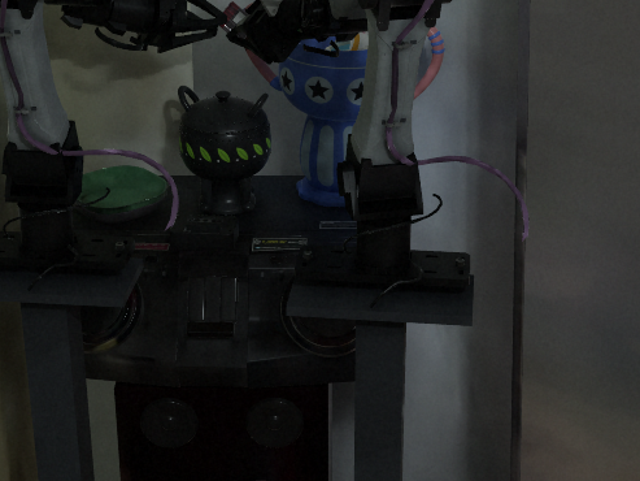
The black pot lid @ (x=244, y=118) is how far from the camera, in cm? Round it. Reply in plain English.
It's roughly 197 cm from the lens.
Estimate the camera's range to the point at (x=349, y=46). Answer in cm. Round it. Reply in plain English.
Around 201 cm.
Can you tell me which is farther away, the point at (x=400, y=315) or the point at (x=172, y=103)? Reply in plain English.
That would be the point at (x=172, y=103).
Report the point-to-point distance between the point at (x=172, y=103) and the black pot lid @ (x=244, y=118). Answer in cm. Round it. Reply in plain English.
Roughly 21 cm in a straight line.
